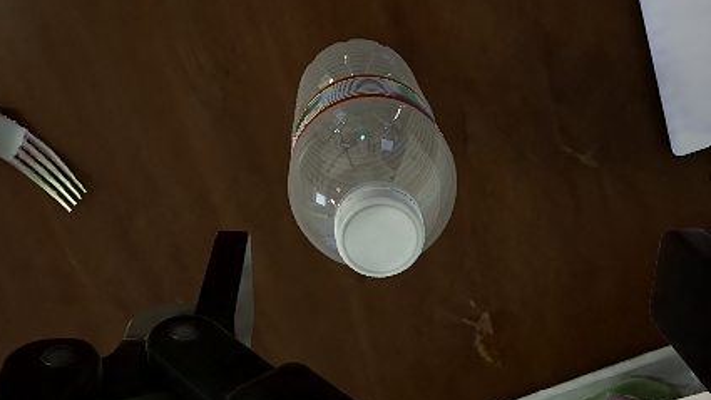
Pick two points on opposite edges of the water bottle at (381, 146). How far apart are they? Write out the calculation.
Real span ≈ 5.5 cm
Edge pixels: (291, 159), (443, 138)
Span in the image = √((443 - 291)² + (159 - 138)²) = 153 px
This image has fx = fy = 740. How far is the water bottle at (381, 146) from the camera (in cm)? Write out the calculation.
Distance from the camera = focal length × real span / span in the image = 740 × 5.5 / 153 = 26.6 cm
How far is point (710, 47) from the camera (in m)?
0.385
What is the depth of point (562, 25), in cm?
39.2
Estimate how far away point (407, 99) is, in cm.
28.4
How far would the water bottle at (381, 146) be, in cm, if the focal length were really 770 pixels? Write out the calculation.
Distance from the camera = focal length × real span / span in the image = 770 × 5.5 / 153 = 27.7 cm
